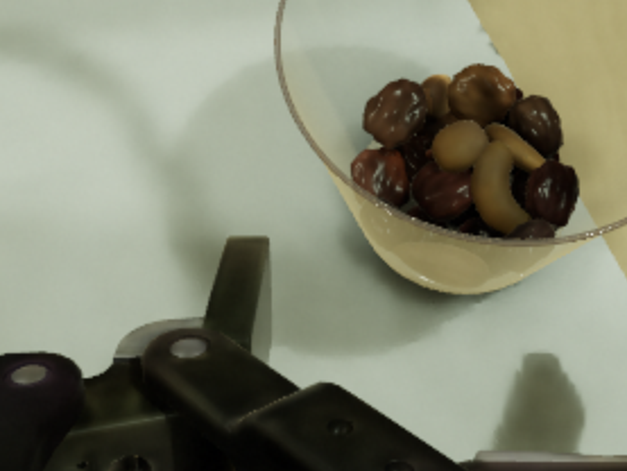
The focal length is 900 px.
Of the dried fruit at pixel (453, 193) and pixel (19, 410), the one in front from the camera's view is pixel (19, 410).
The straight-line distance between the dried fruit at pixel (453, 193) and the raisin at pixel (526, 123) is twenty-six millimetres.
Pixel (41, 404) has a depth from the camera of one hundred five millimetres.
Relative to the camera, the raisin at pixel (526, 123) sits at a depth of two hundred twenty-one millimetres.
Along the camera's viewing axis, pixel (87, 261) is two hundred twenty-nine millimetres out.
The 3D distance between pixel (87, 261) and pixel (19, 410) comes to one hundred twenty-eight millimetres.
